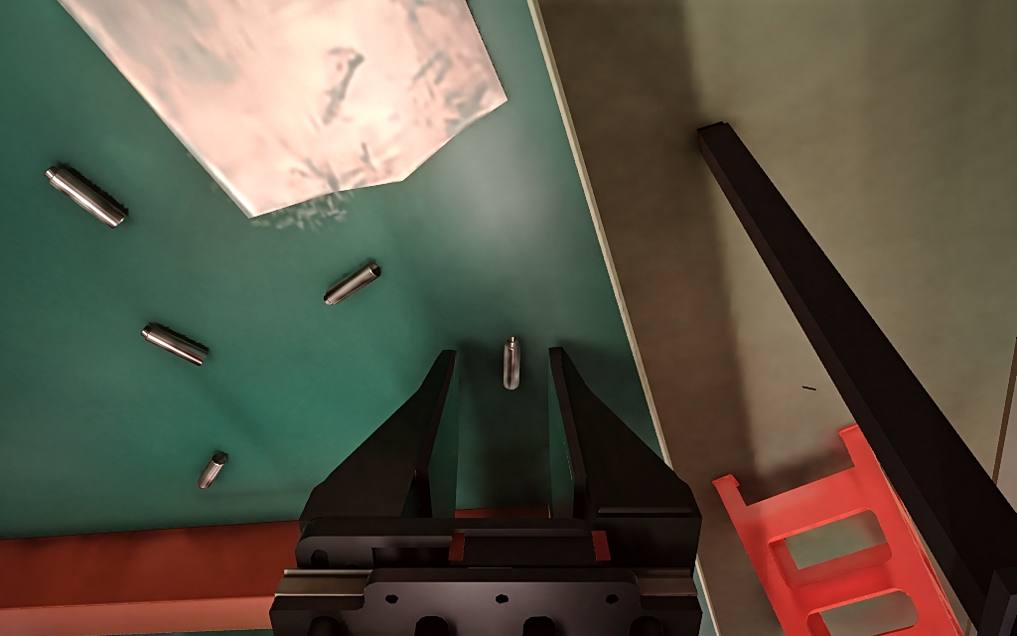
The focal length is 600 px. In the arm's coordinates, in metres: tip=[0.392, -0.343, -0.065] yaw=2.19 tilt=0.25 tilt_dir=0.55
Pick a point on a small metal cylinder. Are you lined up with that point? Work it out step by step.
Small metal cylinder: pixel (508, 363)
Going straight down, the gripper lands at: (505, 367)
Error right in the image ~ 0.001 m
Error up in the image ~ 0.003 m
Image right, in the arm's axes = (cos(yaw), sin(yaw)) = (cos(2.19), sin(2.19)) = (-0.580, 0.814)
Image up, in the arm's axes = (-sin(yaw), cos(yaw)) = (-0.814, -0.580)
Move = error right * image right + error up * image up = 0.001 * (-0.580, 0.814) + 0.003 * (-0.814, -0.580) = (-0.003, -0.001) m
New position = tip + move = (0.392, -0.343) + (-0.003, -0.001) = (0.389, -0.344) m
Length of the move = sqrt((-0.003)**2 + (-0.001)**2) = 0.003 m
Lined up (within 0.02 m)? 0.003 < 0.02, so yes
